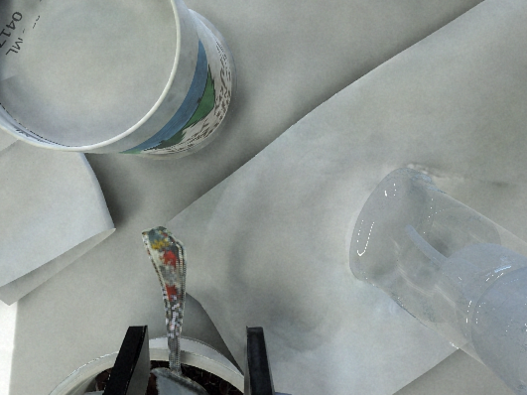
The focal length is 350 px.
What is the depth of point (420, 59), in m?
0.205
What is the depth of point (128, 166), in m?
0.230
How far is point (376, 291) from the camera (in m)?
0.228
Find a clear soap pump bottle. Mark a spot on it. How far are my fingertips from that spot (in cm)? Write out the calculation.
Where the fingertips would meet: pixel (197, 345), depth ~ 13.5 cm
Clear soap pump bottle: pixel (423, 228), depth ~ 16.0 cm
Ahead = object depth - fingertip depth = 16.0 - 13.5 = 2.5 cm
Right of the fingertips ~ 10.2 cm
Down from the fingertips ~ -4.0 cm
Straight-line distance = sqrt(ahead**2 + right**2 + down**2) = sqrt(2.5**2 + 10.2**2 + (-4.0)**2) = 11.2 cm
